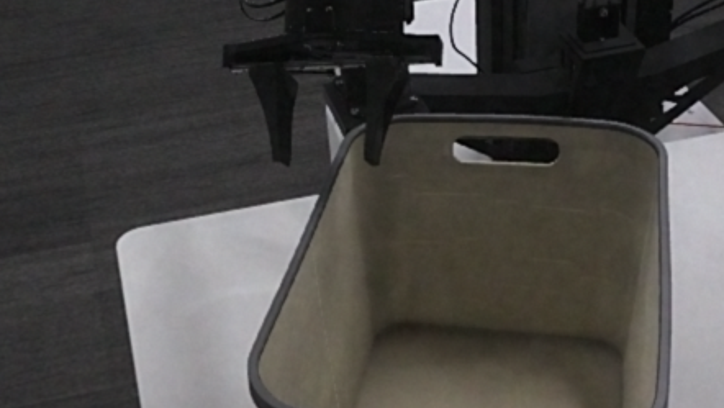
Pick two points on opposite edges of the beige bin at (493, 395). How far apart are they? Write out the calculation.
Actual size ≈ 25.4 cm
Edges: (257, 333), (668, 396)
Size in pixels = √((668 - 257)² + (396 - 333)²) = 416 px
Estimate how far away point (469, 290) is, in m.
1.031
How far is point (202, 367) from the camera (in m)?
1.044
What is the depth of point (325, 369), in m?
0.885
